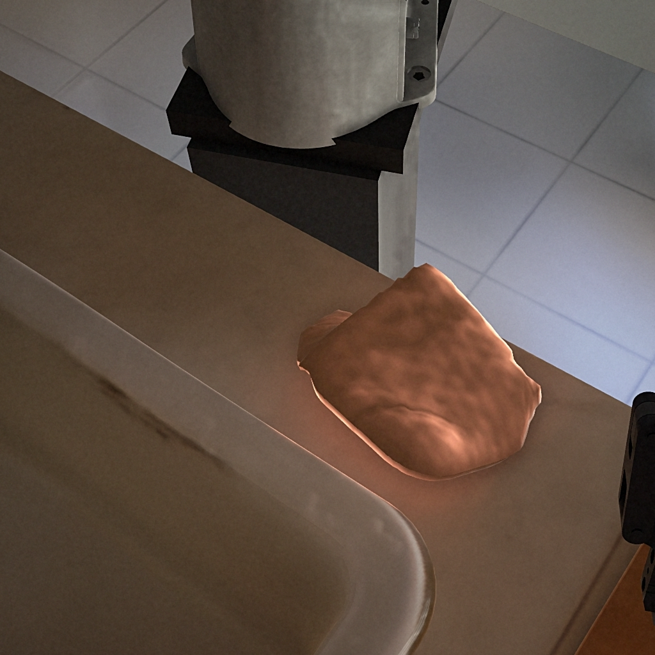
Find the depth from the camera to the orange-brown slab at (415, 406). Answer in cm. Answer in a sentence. The range from the camera to the orange-brown slab at (415, 406) is 53.7 cm.
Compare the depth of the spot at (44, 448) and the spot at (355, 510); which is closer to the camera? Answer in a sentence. Of the spot at (44, 448) and the spot at (355, 510), the shallower in depth is the spot at (355, 510).
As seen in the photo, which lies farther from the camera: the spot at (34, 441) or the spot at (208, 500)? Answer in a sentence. Ranking the spot at (34, 441) and the spot at (208, 500) by depth, the farther comes out as the spot at (34, 441).
